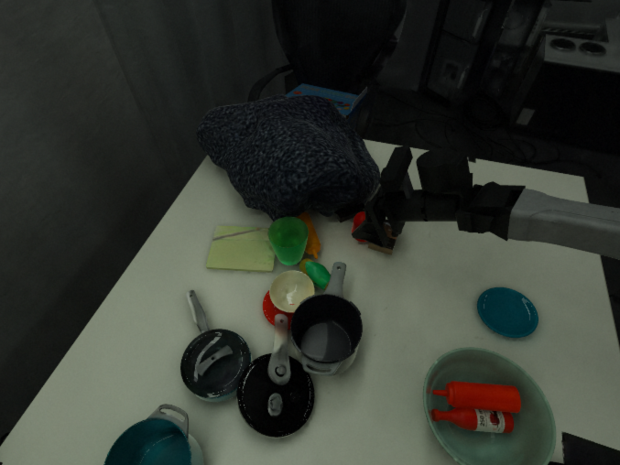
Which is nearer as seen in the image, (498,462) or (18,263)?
(498,462)

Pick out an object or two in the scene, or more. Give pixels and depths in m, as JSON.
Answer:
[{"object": "black pot lid", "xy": [283, 394], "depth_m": 0.556}, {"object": "black saucepan", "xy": [333, 318], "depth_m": 0.659}, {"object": "dark blue cushion", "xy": [340, 171], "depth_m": 0.675}, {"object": "red squeeze bottle", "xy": [466, 394], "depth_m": 0.523}, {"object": "small blue plate", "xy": [520, 319], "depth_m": 0.661}]

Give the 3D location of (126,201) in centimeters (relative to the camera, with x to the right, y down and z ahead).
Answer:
(-53.7, -8.9, 104.7)

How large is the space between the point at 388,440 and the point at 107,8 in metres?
1.076

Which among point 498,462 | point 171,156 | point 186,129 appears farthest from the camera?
point 186,129

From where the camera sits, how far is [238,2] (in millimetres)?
1636

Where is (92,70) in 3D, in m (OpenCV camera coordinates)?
(-0.509, -0.379, 0.836)

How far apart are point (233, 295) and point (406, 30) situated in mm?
2189

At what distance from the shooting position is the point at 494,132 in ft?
7.364

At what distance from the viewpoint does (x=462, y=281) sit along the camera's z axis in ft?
2.350

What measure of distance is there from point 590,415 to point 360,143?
2.225ft

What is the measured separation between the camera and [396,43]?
1.422 meters

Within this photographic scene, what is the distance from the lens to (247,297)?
0.694 metres

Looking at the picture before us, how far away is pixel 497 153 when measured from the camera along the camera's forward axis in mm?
2125

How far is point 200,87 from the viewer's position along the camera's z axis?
4.451 feet

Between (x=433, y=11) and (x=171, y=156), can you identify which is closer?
(x=171, y=156)

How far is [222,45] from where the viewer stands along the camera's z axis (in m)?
1.491

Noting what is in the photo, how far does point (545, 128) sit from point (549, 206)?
2017mm
